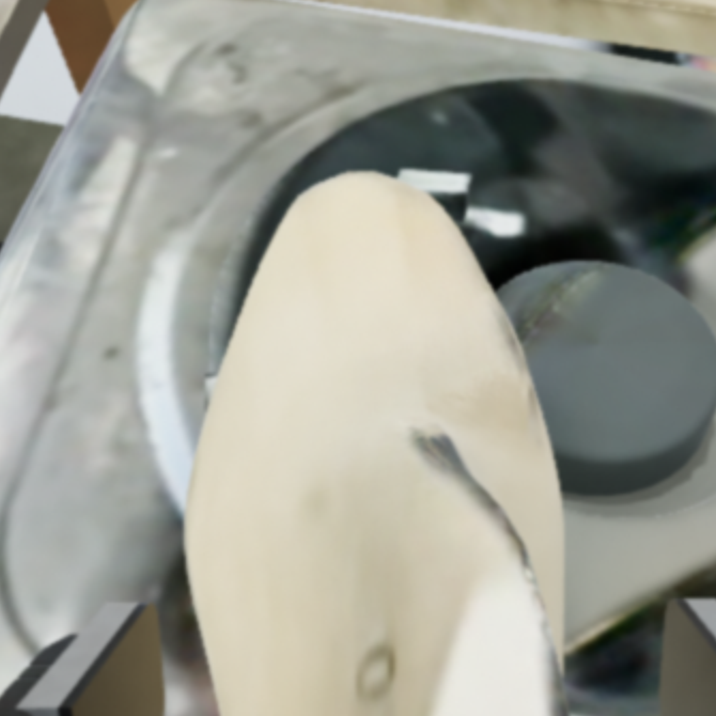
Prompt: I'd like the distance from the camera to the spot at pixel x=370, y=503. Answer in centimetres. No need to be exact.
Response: 15 cm.

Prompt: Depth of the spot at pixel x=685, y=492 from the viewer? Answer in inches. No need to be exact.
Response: 11 in.

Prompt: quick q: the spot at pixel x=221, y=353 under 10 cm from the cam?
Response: No.

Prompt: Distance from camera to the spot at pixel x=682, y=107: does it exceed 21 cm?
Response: Yes.

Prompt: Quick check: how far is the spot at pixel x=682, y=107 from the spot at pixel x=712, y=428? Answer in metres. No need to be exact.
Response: 0.12 m.

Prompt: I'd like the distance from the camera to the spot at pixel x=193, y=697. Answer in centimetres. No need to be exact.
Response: 19 cm.

